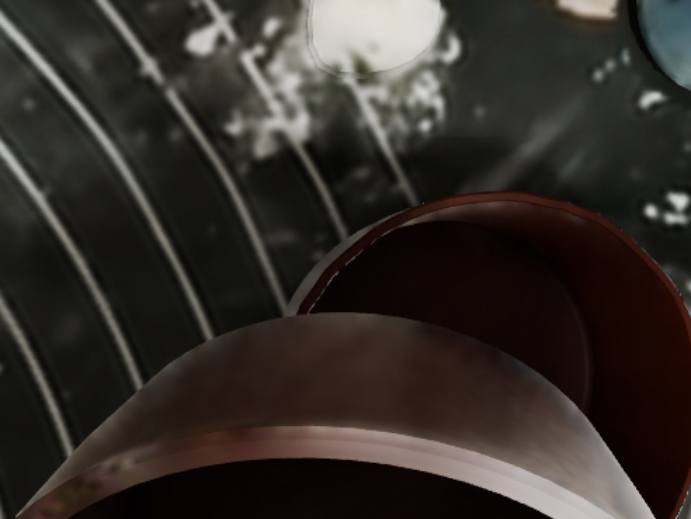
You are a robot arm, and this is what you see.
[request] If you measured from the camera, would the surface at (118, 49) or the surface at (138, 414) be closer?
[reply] surface at (138, 414)
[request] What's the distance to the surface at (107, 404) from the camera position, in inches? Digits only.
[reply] 7.0
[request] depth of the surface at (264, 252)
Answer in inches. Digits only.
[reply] 7.1
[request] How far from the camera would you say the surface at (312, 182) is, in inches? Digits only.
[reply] 7.1
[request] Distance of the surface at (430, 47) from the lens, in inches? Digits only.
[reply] 7.1
